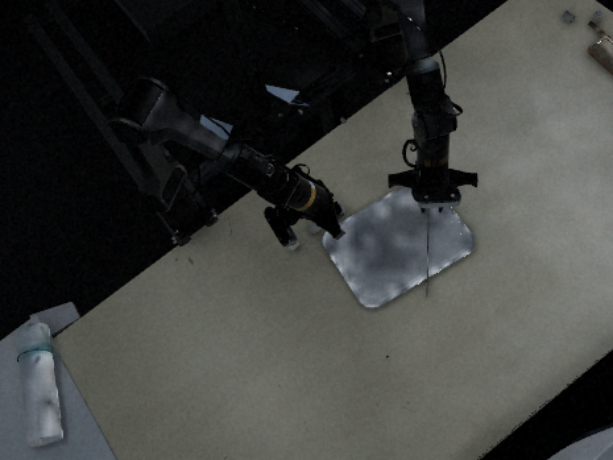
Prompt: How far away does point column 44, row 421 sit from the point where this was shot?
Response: 1.21 metres

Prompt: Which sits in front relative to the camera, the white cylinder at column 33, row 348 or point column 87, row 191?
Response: The white cylinder at column 33, row 348

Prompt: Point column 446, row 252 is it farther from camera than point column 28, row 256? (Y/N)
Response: N

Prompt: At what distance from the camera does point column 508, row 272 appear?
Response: 1.27 metres

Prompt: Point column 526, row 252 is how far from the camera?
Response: 1.29 metres

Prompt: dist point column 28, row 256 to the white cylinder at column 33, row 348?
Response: 1.15 metres

